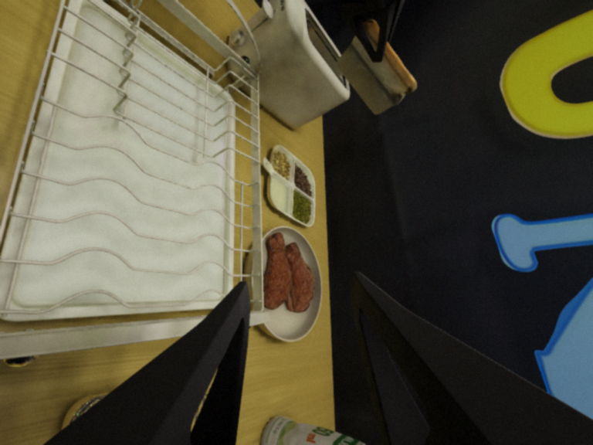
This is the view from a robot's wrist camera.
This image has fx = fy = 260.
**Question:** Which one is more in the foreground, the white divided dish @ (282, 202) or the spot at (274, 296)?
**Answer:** The spot at (274, 296).

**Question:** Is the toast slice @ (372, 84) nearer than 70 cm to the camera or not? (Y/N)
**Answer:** Y.

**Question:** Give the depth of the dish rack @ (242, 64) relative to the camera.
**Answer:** Approximately 44 cm.

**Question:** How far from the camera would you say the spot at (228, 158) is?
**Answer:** Approximately 45 cm.

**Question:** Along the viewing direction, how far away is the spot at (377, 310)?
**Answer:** Approximately 8 cm.

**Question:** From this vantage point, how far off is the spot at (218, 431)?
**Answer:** Approximately 8 cm.

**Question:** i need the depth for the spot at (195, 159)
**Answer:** Approximately 40 cm.

